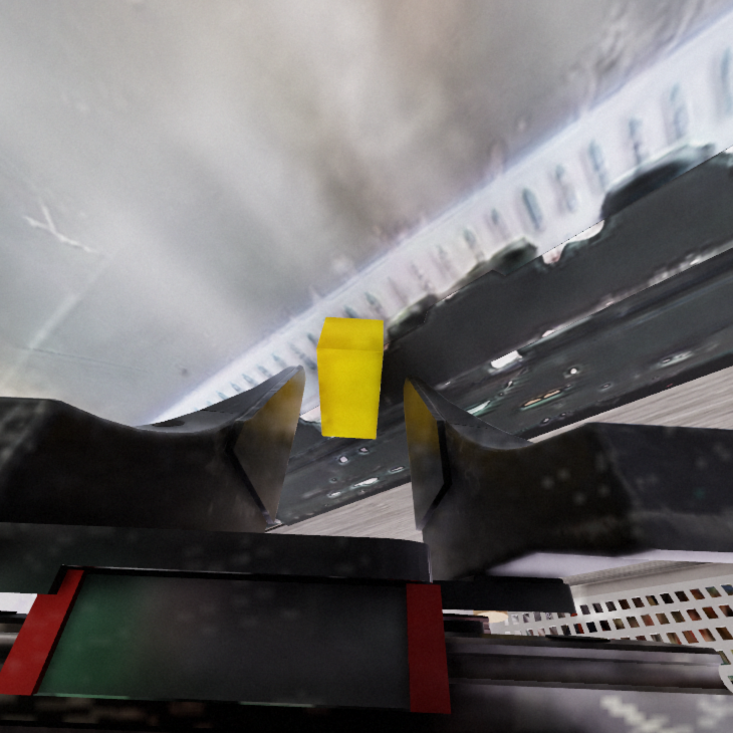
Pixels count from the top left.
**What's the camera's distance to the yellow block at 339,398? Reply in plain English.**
Roughly 13.7 cm from the viewpoint.

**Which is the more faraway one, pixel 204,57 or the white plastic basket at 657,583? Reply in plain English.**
The white plastic basket at 657,583.

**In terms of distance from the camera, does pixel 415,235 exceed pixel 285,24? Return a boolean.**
true

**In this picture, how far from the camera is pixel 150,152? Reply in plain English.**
I'd say 10.8 cm.

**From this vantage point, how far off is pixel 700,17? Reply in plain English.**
Pixel 700,17 sits about 8.4 cm away.

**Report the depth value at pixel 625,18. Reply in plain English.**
8.5 cm.

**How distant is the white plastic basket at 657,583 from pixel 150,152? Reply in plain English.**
It's about 44.8 cm.

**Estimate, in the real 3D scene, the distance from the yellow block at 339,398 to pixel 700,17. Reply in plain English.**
Just about 15.2 cm.

